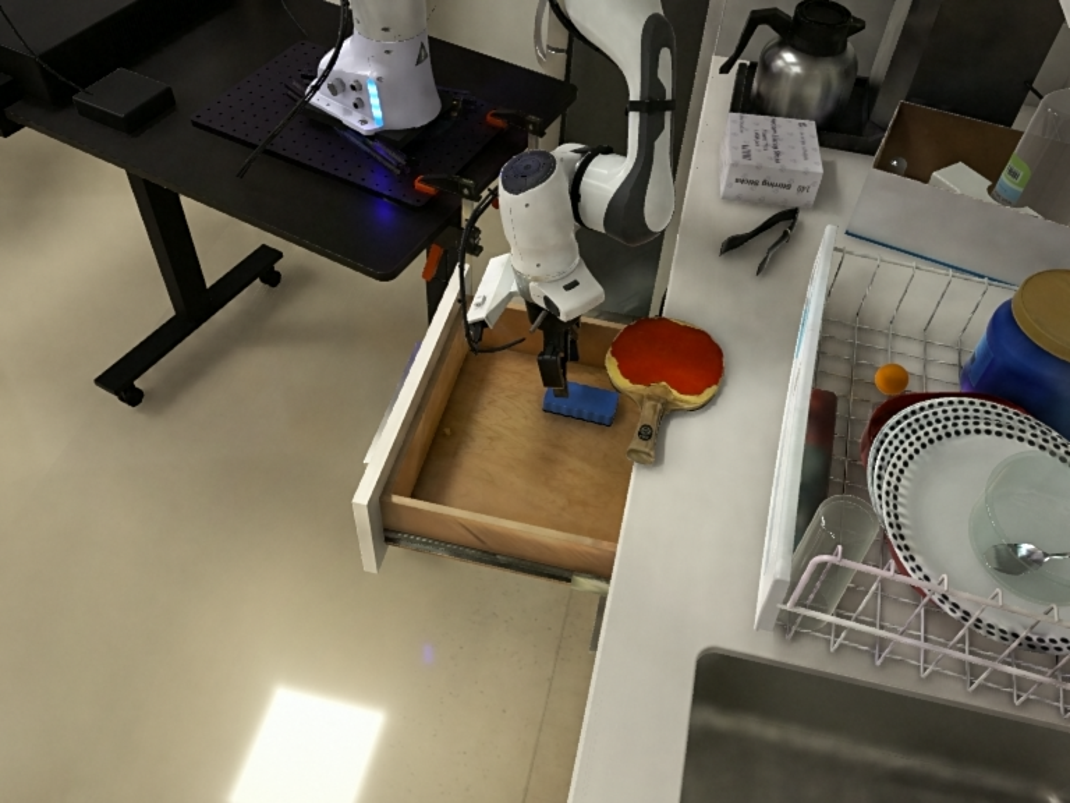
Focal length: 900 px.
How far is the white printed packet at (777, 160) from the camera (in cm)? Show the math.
Real size: about 16.0 cm
Edges: (720, 155), (822, 165)
Size in the image = sqrt((822 - 720)^2 + (165 - 155)^2) = 102 px
Distance = focal length * real size / size in the image = 900 * 16.0 / 102 = 141.2 cm
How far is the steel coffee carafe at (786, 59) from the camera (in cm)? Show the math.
Real size: about 20.6 cm
Edges: (735, 47), (856, 77)
Size in the image = sqrt((856 - 735)^2 + (77 - 47)^2) = 125 px
Distance = focal length * real size / size in the image = 900 * 20.6 / 125 = 148.3 cm
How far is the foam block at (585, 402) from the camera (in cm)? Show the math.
Real size: about 10.7 cm
Edges: (544, 393), (615, 410)
Size in the image = sqrt((615 - 544)^2 + (410 - 393)^2) = 73 px
Distance = focal length * real size / size in the image = 900 * 10.7 / 73 = 131.9 cm
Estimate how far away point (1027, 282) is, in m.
1.067
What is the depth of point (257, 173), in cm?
142.4
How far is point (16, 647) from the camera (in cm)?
178.5
